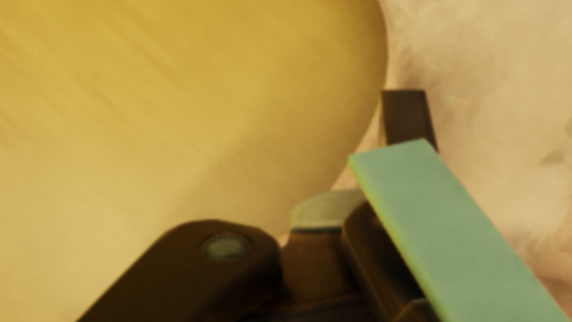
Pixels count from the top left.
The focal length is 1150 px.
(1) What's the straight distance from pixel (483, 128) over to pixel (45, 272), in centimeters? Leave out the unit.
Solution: 9
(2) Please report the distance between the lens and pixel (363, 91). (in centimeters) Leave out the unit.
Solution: 20
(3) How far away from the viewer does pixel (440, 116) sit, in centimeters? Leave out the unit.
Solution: 17
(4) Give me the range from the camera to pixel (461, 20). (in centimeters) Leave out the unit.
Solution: 16
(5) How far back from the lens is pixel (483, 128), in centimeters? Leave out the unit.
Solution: 17
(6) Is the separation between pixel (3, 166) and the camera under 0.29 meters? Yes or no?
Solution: Yes
